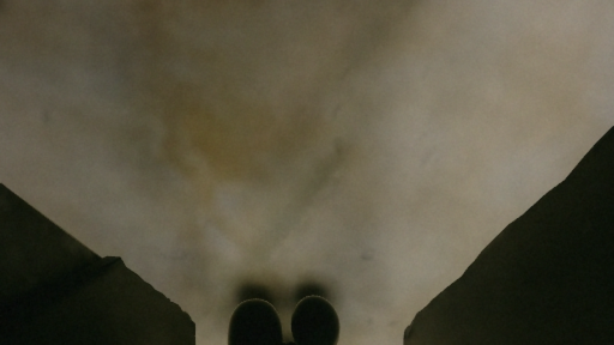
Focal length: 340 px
How far is the spot at 184,297 from the spot at 325,159 in inches? Reply in plain English.

Going straight from the spot at 184,297 to the spot at 325,159 covers 2 inches.

Check whether the distance from the camera to the spot at 325,159 is below 5.1 inches. True or false?

True

Not the pixel distance, the real one: how far is the spot at 298,149 from the spot at 420,120 in inches? Reply in plain English.

The distance of the spot at 298,149 from the spot at 420,120 is about 1 inch.

What's the depth to the spot at 298,149 in inches? Reply in plain English.

The distance between the camera and the spot at 298,149 comes out to 3 inches.

